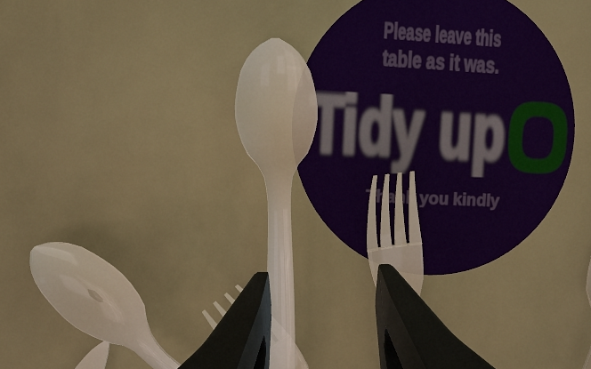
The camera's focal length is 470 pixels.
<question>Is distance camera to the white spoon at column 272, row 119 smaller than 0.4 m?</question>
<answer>Yes</answer>
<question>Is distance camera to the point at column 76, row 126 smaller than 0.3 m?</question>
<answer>Yes</answer>
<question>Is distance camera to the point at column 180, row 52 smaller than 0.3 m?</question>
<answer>Yes</answer>
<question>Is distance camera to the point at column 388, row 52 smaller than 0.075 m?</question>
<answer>No</answer>
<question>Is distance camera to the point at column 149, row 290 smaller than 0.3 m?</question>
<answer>Yes</answer>
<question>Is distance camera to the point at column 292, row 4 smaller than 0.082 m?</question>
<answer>No</answer>
